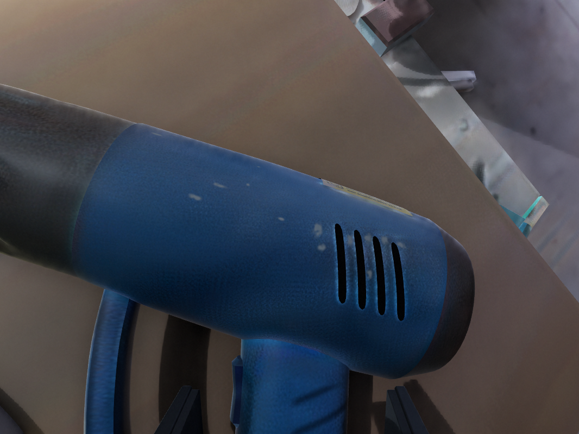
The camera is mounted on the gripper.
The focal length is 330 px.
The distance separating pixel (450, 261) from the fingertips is 0.09 m.
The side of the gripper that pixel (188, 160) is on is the left.
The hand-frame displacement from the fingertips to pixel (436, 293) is 0.05 m right, 0.05 m up and 0.01 m forward.
